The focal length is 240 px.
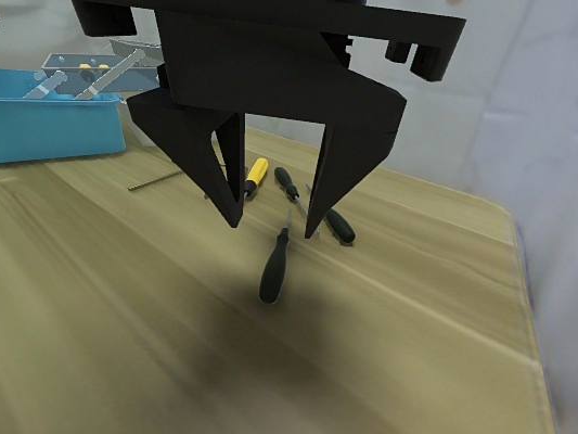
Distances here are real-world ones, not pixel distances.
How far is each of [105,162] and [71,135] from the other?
0.047m

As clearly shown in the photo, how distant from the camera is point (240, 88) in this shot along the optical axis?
7.0 centimetres

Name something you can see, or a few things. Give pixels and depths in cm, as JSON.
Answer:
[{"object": "yellow handled screwdriver", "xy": [254, 181], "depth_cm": 27.7}, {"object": "black screwdriver", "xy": [268, 277], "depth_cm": 16.1}]

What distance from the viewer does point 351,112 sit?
69 mm

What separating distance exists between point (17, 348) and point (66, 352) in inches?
0.93

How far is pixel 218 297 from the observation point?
16.2 cm

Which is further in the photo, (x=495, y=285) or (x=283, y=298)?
(x=495, y=285)

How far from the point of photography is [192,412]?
11.1 centimetres

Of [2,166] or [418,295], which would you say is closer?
[418,295]

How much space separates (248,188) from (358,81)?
0.209 m

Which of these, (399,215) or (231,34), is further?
(399,215)

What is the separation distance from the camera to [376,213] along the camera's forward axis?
0.272m

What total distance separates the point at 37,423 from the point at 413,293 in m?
0.215

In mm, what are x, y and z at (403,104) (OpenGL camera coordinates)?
(32, 31, -65)

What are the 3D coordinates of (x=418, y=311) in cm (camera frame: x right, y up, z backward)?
(9.2, -6.7, -16.4)

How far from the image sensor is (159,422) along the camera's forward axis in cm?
10.7

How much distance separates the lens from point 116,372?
0.122 meters

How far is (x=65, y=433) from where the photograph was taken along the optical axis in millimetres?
103
